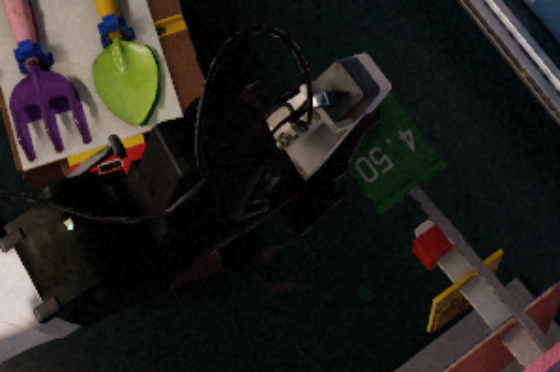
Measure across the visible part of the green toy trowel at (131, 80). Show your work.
Physical size ≈ 7.9 cm
Endpoints: (94, 61), (155, 92)
Apparent size = sqrt((155 - 94)^2 + (92 - 61)^2) = 68 px
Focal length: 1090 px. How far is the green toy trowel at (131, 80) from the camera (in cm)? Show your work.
Depth = focal length * physical size / apparent size = 1090 * 7.9 / 68 = 126.6 cm
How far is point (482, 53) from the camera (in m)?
1.289
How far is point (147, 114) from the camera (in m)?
1.168
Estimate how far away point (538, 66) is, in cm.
119.0
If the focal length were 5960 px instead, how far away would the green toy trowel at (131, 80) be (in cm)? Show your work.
Depth = focal length * physical size / apparent size = 5960 * 7.9 / 68 = 692.4 cm
